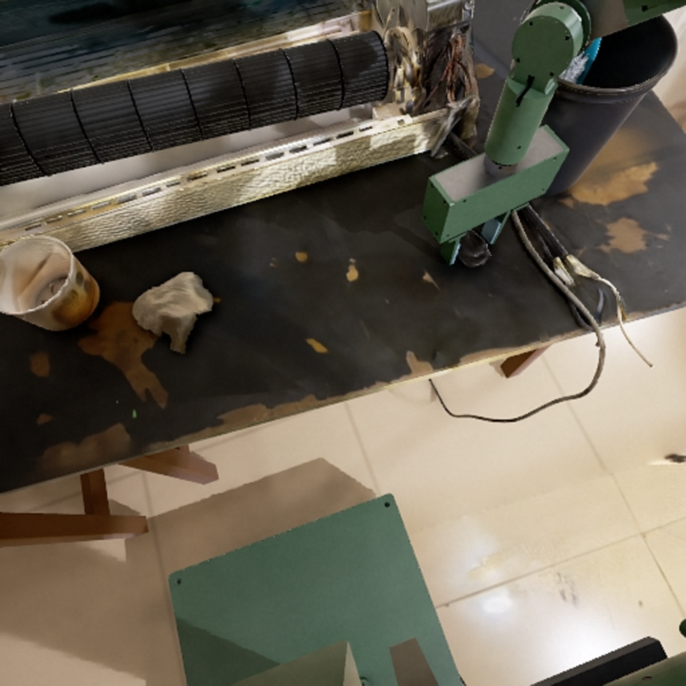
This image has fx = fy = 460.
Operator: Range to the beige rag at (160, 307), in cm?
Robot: approx. 60.9 centimetres
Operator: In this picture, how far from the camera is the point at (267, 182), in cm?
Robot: approx. 67.3 centimetres
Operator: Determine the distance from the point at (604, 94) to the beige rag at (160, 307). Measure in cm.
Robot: approx. 58.7 centimetres
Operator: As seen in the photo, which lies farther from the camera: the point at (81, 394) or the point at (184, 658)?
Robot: the point at (184, 658)
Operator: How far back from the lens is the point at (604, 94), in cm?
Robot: approx. 50.6 centimetres
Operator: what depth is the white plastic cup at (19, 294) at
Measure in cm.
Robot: approx. 61.9 centimetres
